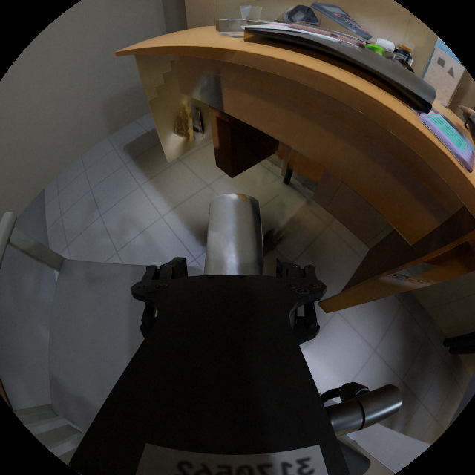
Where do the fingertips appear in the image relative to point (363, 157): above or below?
below

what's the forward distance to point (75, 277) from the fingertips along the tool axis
17.8 cm

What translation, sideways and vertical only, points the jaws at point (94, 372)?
left: 28.8 cm, then down: 26.5 cm

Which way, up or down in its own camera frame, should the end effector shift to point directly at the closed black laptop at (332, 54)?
up

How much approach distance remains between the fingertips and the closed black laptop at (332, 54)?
4.1 cm

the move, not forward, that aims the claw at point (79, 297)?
left: 35.3 cm, then down: 13.7 cm

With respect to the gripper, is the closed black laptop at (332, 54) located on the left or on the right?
right

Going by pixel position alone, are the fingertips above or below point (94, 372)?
above

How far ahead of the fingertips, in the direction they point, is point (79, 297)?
15.2 cm

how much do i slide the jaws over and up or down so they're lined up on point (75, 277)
left: 37.9 cm, then down: 10.0 cm

